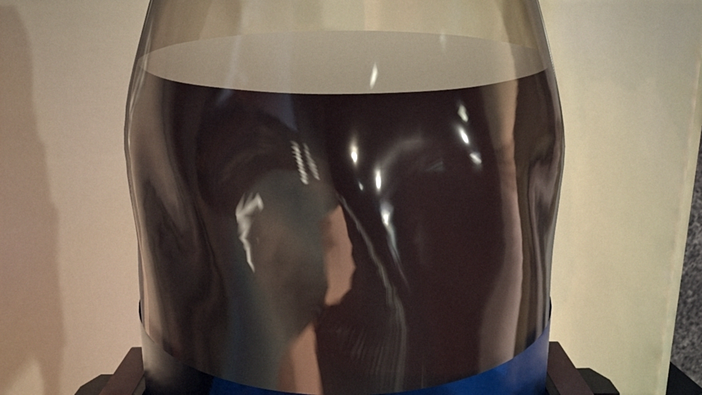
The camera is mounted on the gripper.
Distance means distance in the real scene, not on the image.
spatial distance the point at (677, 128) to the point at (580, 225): 5.0 cm.
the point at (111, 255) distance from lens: 25.1 cm.
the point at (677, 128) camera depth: 20.2 cm.
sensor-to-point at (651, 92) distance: 20.9 cm.
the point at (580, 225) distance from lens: 24.4 cm.
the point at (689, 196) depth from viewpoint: 20.5 cm.
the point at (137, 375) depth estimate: 13.4 cm.
